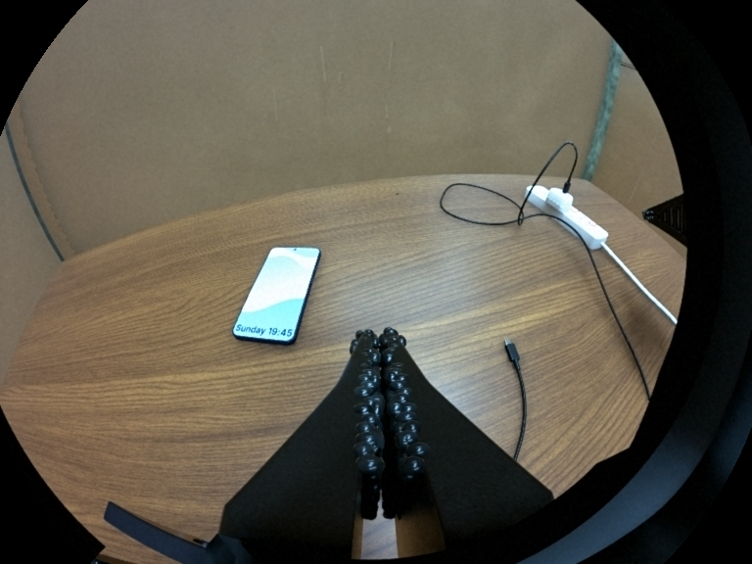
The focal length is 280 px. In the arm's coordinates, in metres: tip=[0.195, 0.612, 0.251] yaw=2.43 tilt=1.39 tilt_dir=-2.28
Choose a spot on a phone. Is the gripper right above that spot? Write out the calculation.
Phone: pixel (276, 277)
Going straight down, the gripper lands at: (374, 441)
Offset right in the picture ≈ -0.121 m
Offset up in the picture ≈ 0.191 m
Picture right, in the arm's axes = (cos(yaw), sin(yaw)) = (cos(2.43), sin(2.43)) = (-0.757, 0.653)
Picture up, in the arm's axes = (-sin(yaw), cos(yaw)) = (-0.653, -0.757)
Move = offset right × picture right + offset up × picture up = -0.121 × (-0.757, 0.653) + 0.191 × (-0.653, -0.757) = (-0.033, -0.224) m
Goal = tip + move = (0.195, 0.612) + (-0.033, -0.224) = (0.162, 0.388) m
Distance to move = √((-0.033)² + (-0.224)²) = 0.226 m
Lined up (within 0.02 m)? 0.226 ≥ 0.02, so no
